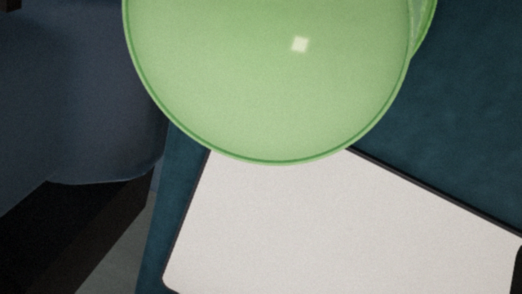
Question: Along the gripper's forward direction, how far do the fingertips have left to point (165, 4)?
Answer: 0.136 meters

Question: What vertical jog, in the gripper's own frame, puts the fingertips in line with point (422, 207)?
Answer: 0.095 meters down

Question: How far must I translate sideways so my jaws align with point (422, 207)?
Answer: 0.121 meters right

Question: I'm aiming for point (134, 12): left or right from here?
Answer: left

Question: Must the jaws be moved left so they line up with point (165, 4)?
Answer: yes

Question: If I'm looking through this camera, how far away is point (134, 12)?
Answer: 0.198 meters

